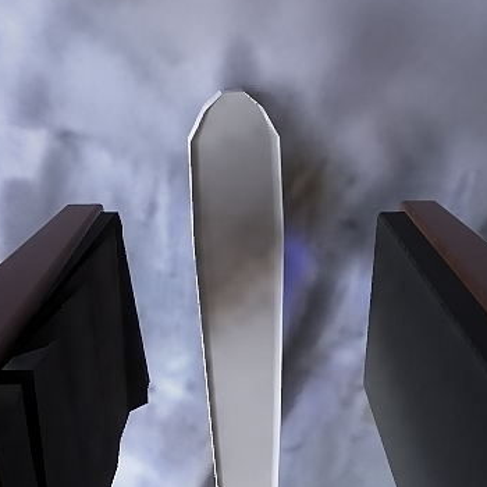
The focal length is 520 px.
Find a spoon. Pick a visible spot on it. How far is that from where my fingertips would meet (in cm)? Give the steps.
Where the fingertips would meet: pixel (252, 303), depth ≈ 6.6 cm
Spoon: pixel (251, 333), depth ≈ 7.7 cm
Ahead = object depth - fingertip depth = 7.7 - 6.6 = 1.1 cm
Right of the fingertips ≈ 0.0 cm
Down from the fingertips ≈ 0.7 cm
Total distance = √(ahead² + right² + down²) = √(1.1² + 0.0² + 0.7²) = 1.3 cm
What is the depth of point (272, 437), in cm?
8.3
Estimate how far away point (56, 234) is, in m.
0.053
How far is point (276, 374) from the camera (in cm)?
8.0
